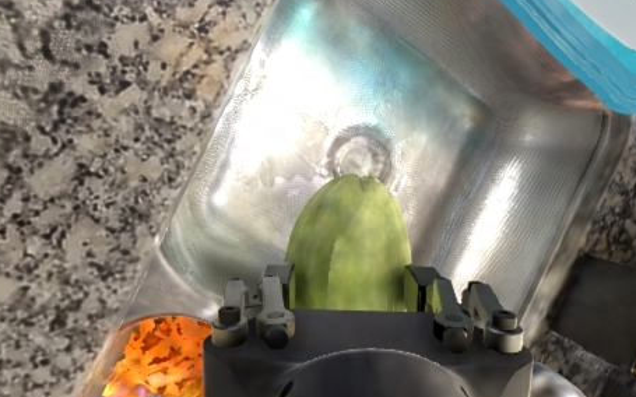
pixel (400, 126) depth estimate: 50.4 centimetres
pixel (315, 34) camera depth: 45.9 centimetres
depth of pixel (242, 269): 41.3 centimetres
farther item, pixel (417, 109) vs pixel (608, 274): Pixel (417, 109)
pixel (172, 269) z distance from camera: 30.9 centimetres
